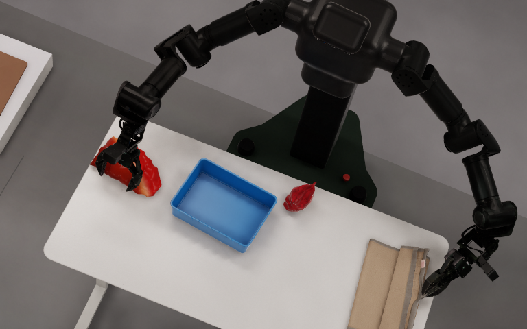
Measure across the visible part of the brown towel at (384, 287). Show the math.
Actual size: about 21.1 cm
Edges: (358, 281), (423, 297)
Size in the image = sqrt((423 - 358)^2 + (297 - 281)^2) = 67 px
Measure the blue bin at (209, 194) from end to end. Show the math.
Actual size: about 29.0 cm
Edges: (183, 183), (261, 226)
Size in the image = sqrt((261 - 183)^2 + (226 - 183)^2) = 89 px
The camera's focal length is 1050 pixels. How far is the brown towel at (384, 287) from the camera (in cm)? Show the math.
Distance = focal length * actual size / size in the image = 1050 * 21.1 / 67 = 330.7 cm
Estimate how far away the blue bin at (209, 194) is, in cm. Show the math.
Distance = focal length * actual size / size in the image = 1050 * 29.0 / 89 = 342.1 cm
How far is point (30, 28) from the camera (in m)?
4.627
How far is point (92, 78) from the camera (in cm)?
454.2
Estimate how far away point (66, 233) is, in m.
3.300
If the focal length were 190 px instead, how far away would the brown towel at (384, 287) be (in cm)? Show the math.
Distance = focal length * actual size / size in the image = 190 * 21.1 / 67 = 59.8 cm
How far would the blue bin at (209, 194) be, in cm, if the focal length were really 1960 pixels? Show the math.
Distance = focal length * actual size / size in the image = 1960 * 29.0 / 89 = 638.7 cm
